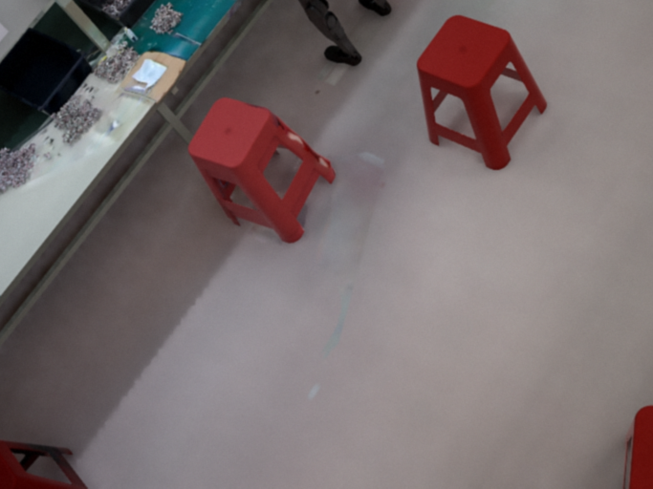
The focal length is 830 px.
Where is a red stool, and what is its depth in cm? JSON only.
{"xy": [229, 125], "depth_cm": 328.3}
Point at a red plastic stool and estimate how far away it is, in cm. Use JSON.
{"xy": [297, 209], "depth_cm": 351.4}
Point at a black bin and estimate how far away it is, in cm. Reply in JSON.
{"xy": [23, 75], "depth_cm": 360.5}
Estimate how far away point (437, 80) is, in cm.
311.5
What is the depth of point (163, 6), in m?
3.438
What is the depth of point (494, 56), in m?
3.037
